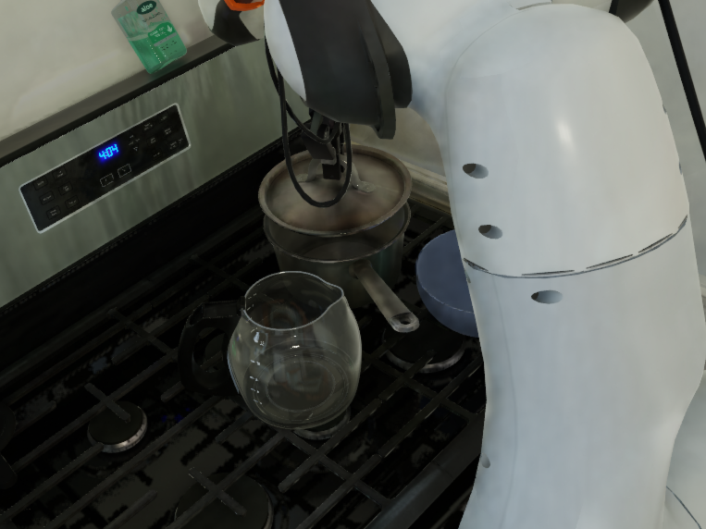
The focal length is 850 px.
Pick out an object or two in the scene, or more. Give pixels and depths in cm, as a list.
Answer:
- green bottle (151,43): 113.1 cm
- glass coffee carafe (307,360): 89.5 cm

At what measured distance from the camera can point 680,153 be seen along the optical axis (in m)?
1.07

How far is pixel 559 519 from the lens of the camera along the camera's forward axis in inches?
17.06

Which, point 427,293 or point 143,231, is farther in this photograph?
point 143,231

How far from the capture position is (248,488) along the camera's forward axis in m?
0.95

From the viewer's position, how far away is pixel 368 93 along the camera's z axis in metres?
0.43

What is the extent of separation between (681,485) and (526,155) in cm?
21.4

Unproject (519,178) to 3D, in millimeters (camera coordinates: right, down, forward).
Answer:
(73, -38, 386)

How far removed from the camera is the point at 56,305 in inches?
44.55

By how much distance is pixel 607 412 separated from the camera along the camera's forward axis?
419 millimetres

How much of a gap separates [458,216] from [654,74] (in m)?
0.71

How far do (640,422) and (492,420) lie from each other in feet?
0.25

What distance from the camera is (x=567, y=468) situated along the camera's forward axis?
0.43 meters

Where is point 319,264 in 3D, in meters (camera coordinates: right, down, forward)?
(-0.042, 0.001, 1.054)

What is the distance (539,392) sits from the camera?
16.88 inches

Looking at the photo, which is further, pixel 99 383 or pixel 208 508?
pixel 99 383

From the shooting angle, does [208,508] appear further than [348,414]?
No

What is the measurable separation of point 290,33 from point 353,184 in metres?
0.64
